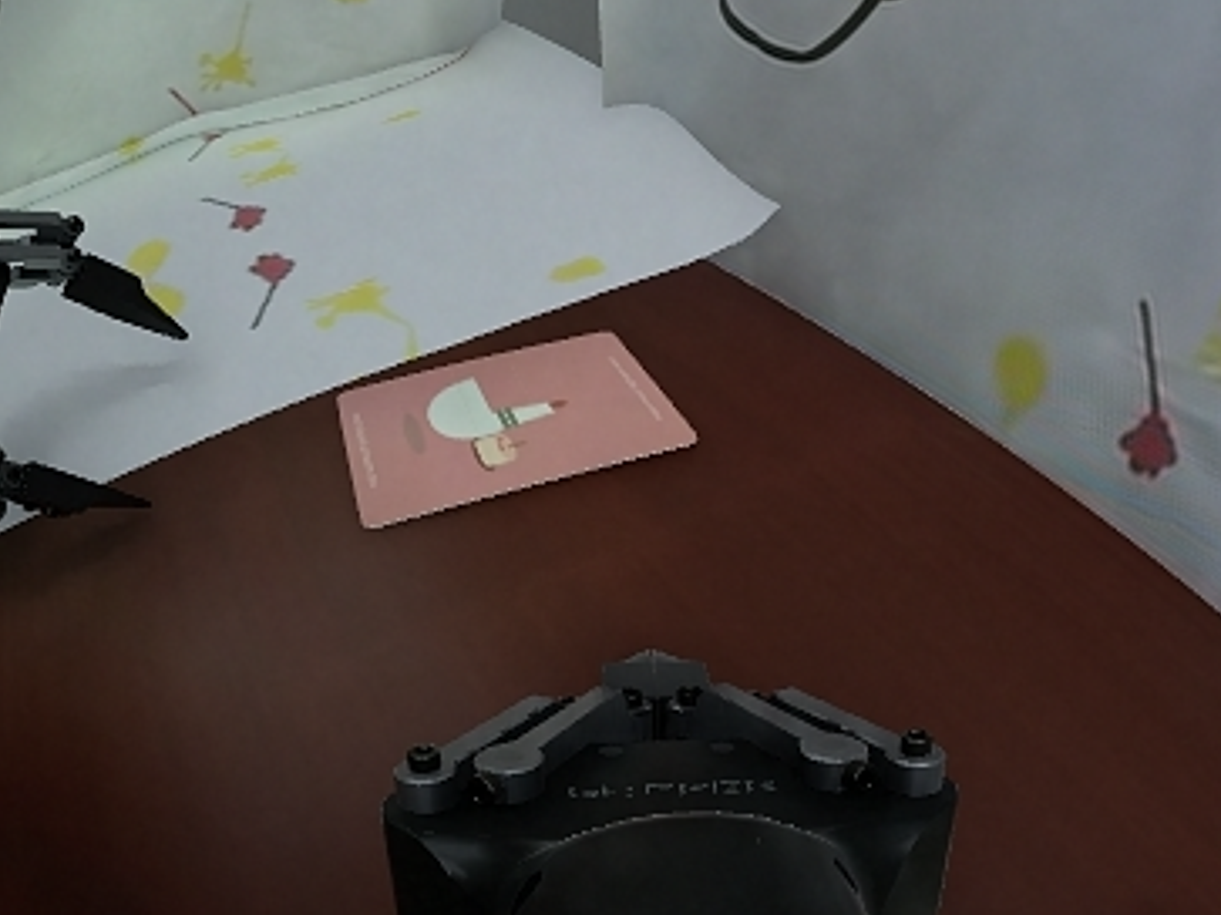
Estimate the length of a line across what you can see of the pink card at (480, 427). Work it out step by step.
Actual size ≈ 13.2 cm
Edges: (349, 462), (652, 382)
Apparent size = √((652 - 349)² + (462 - 382)²) = 313 px
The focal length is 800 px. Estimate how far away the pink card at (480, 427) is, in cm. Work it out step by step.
Depth = focal length · actual size / apparent size = 800 · 13.2 / 313 = 33.7 cm
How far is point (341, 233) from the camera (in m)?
0.382
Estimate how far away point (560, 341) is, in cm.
36.9
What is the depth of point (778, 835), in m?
0.088
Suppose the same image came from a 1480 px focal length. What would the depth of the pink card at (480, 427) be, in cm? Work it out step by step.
Depth = focal length · actual size / apparent size = 1480 · 13.2 / 313 = 62.4 cm
